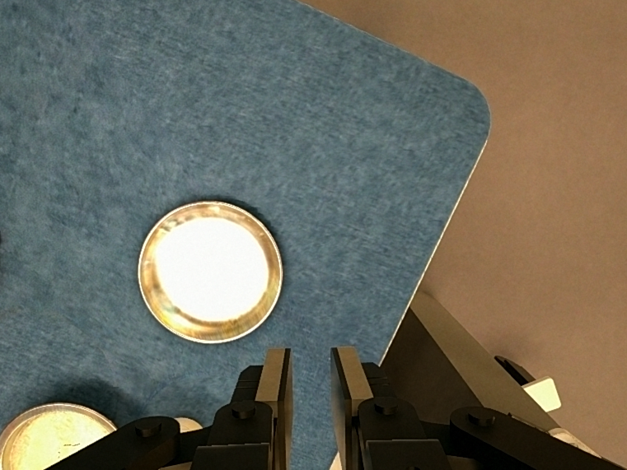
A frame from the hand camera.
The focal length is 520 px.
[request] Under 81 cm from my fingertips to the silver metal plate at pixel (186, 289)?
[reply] Yep
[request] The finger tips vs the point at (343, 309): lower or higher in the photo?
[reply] Lower
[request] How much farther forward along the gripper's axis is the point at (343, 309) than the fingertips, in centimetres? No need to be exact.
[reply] 37 cm
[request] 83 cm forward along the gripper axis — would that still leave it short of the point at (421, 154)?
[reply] Nope
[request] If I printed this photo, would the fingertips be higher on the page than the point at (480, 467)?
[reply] Yep
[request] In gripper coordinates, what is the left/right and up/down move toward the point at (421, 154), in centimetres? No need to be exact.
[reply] Right: 11 cm and up: 7 cm
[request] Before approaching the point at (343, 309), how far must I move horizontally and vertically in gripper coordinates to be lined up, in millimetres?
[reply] Right: 40 mm and down: 83 mm
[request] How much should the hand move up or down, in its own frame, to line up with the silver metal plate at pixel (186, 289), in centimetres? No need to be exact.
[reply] Down: 6 cm
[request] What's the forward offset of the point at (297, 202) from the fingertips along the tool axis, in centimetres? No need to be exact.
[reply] 37 cm
